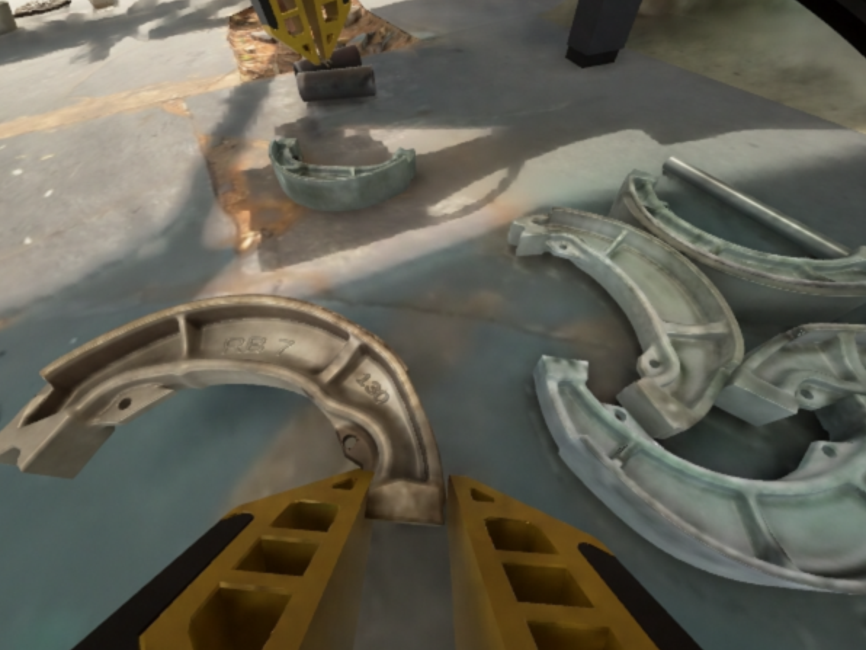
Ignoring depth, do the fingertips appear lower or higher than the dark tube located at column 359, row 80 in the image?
lower
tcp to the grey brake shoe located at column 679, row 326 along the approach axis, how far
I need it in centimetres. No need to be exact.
about 6cm
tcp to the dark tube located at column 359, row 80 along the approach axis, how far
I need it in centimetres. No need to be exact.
about 31cm
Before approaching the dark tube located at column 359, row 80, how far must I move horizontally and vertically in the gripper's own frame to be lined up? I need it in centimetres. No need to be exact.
7cm to the left, 21cm up
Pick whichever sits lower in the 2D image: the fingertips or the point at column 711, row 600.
the point at column 711, row 600
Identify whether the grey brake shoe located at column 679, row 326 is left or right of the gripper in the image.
right
